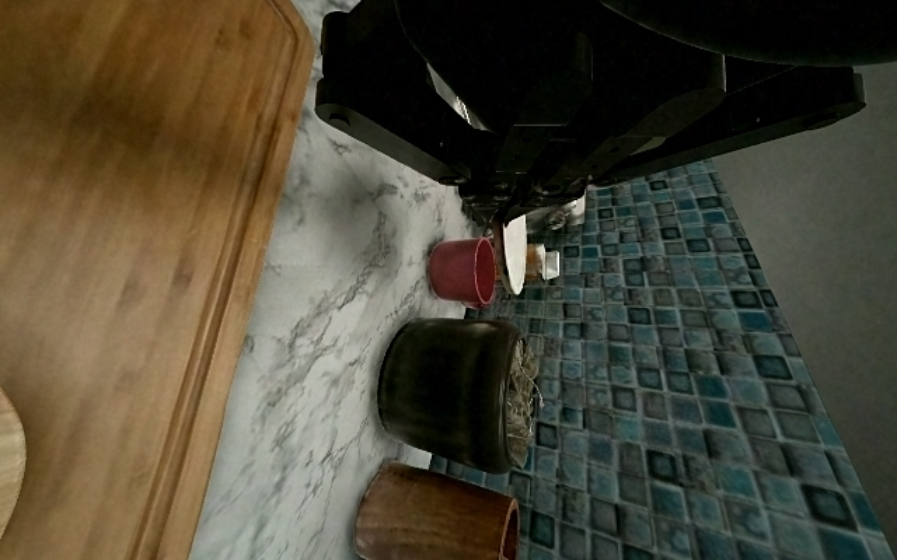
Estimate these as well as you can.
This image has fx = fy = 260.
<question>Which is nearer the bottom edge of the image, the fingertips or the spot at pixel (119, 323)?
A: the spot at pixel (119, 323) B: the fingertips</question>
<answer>A: the spot at pixel (119, 323)</answer>
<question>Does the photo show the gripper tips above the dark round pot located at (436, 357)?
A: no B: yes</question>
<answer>B: yes</answer>
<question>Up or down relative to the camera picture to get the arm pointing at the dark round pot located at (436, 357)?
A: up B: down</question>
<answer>B: down</answer>
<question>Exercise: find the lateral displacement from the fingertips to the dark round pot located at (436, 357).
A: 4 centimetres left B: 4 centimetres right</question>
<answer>A: 4 centimetres left</answer>
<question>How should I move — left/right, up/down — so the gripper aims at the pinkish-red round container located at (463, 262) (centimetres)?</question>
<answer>1 centimetre left / 1 centimetre down</answer>
